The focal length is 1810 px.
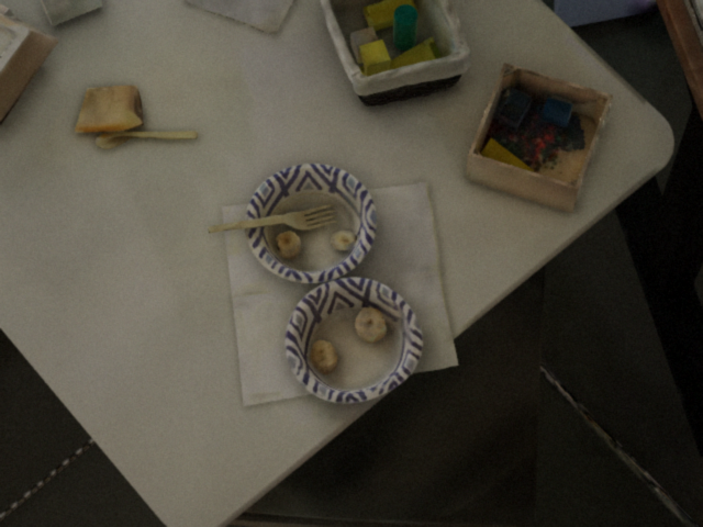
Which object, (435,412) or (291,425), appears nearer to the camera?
(291,425)

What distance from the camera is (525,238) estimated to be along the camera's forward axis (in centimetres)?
210.0

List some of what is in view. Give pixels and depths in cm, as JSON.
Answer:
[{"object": "wooden utensil", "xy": [110, 139], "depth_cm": 215.2}, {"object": "wooden box", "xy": [555, 186], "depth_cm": 206.4}, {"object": "patterned paper bowl", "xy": [336, 191], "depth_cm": 210.4}, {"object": "dark block", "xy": [516, 111], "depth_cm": 212.1}]

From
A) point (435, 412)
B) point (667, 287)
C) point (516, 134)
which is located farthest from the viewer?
point (667, 287)

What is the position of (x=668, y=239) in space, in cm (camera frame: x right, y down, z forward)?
(45.2, -3.4, 258.3)

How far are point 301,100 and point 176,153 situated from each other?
0.164 meters

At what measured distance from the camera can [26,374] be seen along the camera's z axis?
281.8cm

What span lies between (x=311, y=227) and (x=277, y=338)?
0.458ft

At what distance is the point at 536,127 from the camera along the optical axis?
7.035 feet

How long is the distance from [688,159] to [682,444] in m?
0.555

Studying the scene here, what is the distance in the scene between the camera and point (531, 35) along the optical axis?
220.9 cm

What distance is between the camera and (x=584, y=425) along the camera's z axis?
2.772m

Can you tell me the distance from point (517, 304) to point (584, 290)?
51.9 centimetres

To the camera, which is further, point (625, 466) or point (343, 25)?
point (625, 466)

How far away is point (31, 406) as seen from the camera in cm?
279.7

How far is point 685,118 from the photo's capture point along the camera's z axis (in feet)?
9.768

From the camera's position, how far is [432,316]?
6.751 feet

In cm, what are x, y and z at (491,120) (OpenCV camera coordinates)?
(16.6, -17.0, 214.9)
